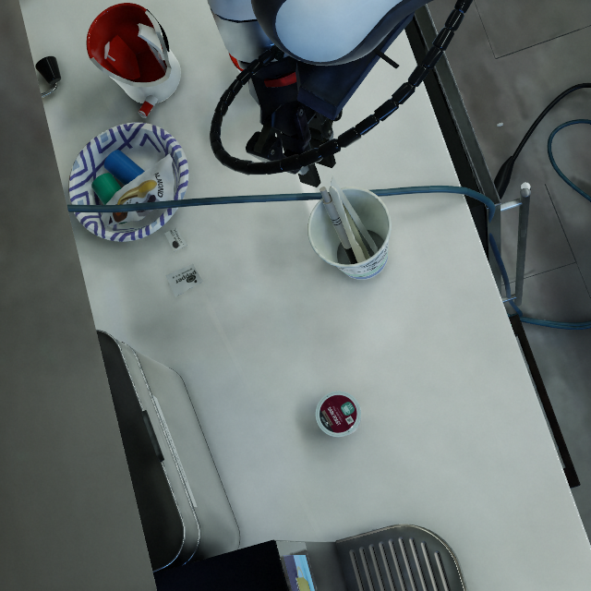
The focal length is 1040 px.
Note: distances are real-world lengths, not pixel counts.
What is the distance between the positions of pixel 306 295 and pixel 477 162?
0.887 feet

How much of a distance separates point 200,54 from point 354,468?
1.807 feet

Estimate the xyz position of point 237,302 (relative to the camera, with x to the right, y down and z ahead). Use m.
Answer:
(-0.068, 0.008, 1.220)

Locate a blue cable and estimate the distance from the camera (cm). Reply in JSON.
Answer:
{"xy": [154, 205], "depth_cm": 111.5}

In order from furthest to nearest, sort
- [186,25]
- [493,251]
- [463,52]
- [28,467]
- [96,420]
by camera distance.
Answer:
[463,52], [493,251], [186,25], [96,420], [28,467]

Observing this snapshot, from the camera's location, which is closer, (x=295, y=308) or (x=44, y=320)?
(x=44, y=320)

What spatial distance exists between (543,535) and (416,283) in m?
0.308

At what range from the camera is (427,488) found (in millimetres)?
1129

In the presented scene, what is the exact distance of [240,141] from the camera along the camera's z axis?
126.7 cm

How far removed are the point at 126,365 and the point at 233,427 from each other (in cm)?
22.3

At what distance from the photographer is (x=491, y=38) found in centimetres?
216.2

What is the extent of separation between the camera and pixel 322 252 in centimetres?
112.7

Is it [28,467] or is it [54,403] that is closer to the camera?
[28,467]

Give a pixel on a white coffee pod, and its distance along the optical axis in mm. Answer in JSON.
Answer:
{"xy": [333, 413], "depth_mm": 1121}

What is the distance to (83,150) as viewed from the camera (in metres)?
1.264

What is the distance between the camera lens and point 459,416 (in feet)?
3.742

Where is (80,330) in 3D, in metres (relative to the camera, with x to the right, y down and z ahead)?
(-0.120, 0.019, 0.578)

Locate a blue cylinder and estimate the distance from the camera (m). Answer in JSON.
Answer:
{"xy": [124, 170], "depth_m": 1.253}

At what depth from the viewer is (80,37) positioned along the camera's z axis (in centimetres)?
134.5

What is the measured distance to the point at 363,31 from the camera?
0.731 metres
